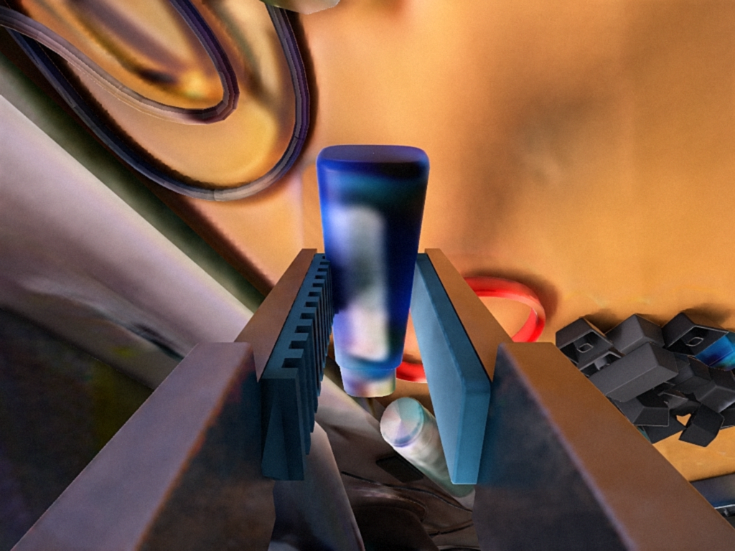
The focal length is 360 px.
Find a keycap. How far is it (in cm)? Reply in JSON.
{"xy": [645, 328], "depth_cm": 15.5}
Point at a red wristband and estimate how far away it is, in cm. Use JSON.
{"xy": [527, 331], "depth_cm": 15.9}
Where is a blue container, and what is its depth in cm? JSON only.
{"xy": [392, 178], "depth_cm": 6.4}
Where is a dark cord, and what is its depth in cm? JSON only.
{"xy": [16, 28], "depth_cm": 8.1}
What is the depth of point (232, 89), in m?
0.092
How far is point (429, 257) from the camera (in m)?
0.079
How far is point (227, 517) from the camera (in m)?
0.031
